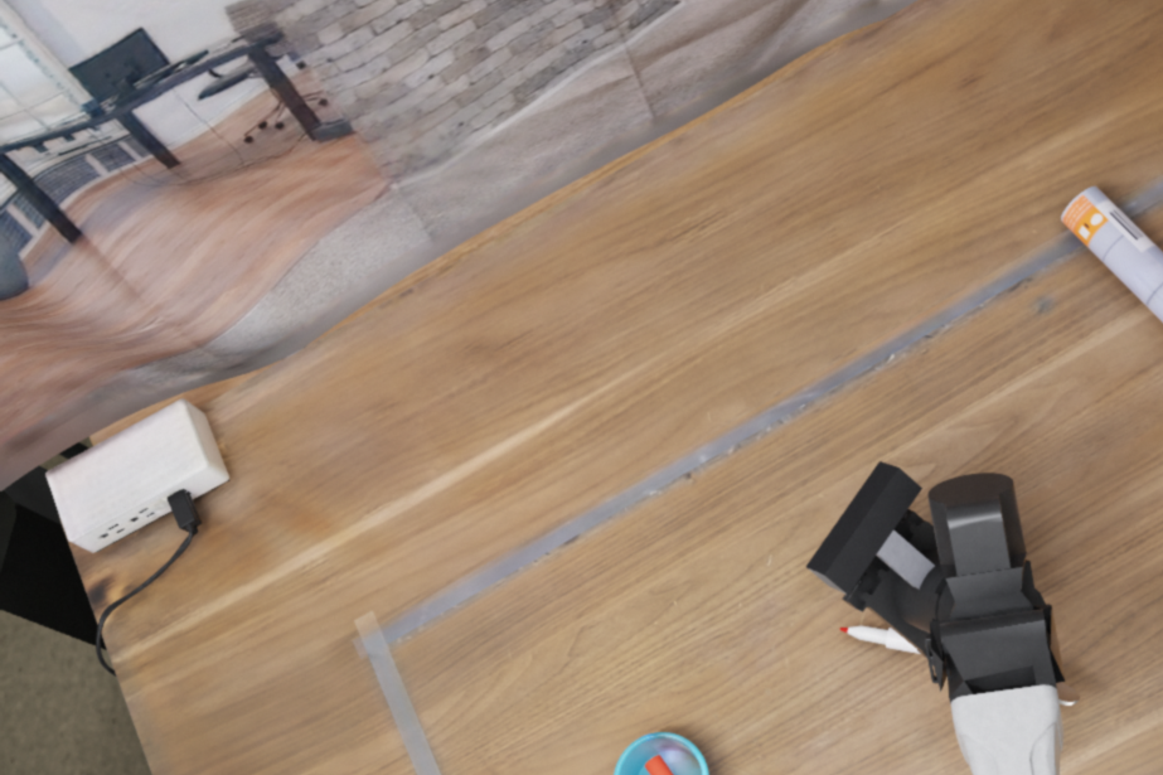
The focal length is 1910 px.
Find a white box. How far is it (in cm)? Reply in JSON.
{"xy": [174, 456], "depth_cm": 162.6}
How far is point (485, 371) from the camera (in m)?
1.636
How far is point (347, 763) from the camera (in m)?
1.556
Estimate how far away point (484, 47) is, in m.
1.512
